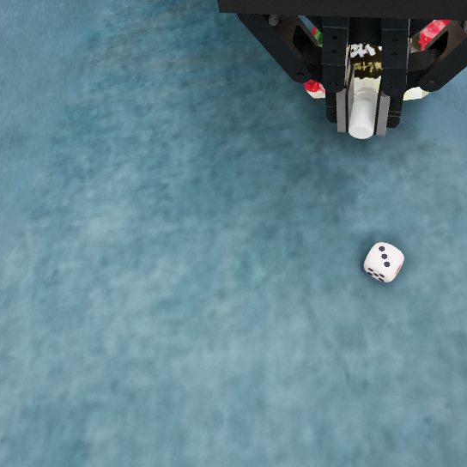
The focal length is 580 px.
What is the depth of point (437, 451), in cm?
30.1
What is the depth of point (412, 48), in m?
0.360
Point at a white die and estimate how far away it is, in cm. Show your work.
Pixel: (389, 265)
Endpoints: (374, 277), (393, 246)
Apparent span = √((393 - 374)² + (277 - 246)²) = 36 px
Physical span ≈ 2.2 cm
Distance = focal length × physical span / apparent span = 580 × 2.2 / 36 = 35.4 cm
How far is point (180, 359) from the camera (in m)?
0.353
